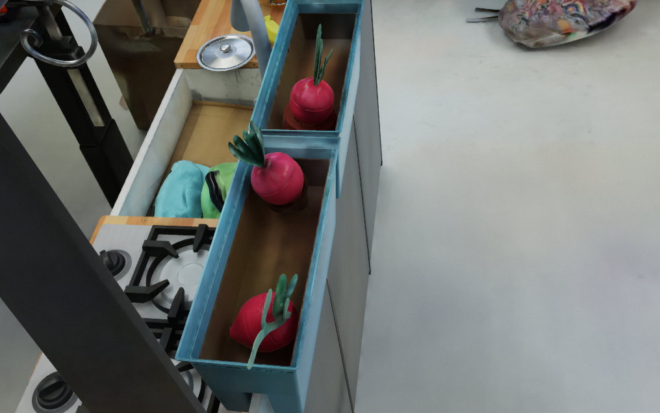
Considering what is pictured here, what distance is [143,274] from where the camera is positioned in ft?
2.531

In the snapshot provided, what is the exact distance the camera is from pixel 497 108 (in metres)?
1.771

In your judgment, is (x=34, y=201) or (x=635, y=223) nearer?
(x=34, y=201)

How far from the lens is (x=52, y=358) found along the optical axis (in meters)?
0.376

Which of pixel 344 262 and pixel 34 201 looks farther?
pixel 344 262

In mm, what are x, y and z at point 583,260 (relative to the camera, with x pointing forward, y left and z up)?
(1419, -545, -116)

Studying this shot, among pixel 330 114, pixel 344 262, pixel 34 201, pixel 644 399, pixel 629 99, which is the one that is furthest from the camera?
pixel 629 99

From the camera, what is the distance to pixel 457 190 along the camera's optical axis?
1590mm

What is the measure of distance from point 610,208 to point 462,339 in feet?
1.607

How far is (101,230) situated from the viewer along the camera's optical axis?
824 millimetres

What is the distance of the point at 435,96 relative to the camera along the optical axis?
1.829 m

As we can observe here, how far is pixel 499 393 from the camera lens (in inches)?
48.86

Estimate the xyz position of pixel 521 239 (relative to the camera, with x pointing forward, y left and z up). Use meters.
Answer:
(1.474, -0.429, -0.073)

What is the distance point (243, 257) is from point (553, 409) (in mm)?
821

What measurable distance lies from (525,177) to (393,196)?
12.67 inches

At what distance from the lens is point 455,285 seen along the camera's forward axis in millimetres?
1412

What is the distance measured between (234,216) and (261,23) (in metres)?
0.283
